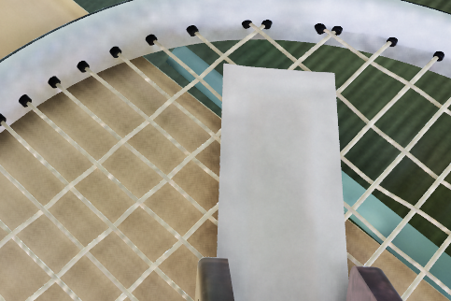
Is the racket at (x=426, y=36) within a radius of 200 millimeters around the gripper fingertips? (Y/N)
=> Y
